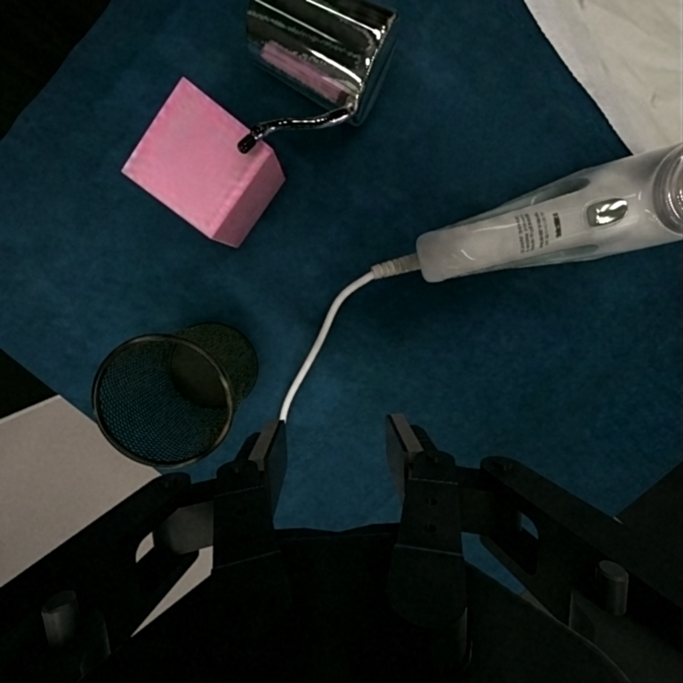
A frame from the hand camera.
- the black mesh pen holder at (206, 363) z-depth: 13 inches
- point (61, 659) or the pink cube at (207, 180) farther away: The pink cube at (207, 180)
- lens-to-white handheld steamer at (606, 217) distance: 9 inches
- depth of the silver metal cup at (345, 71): 9 inches
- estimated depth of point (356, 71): 9 inches
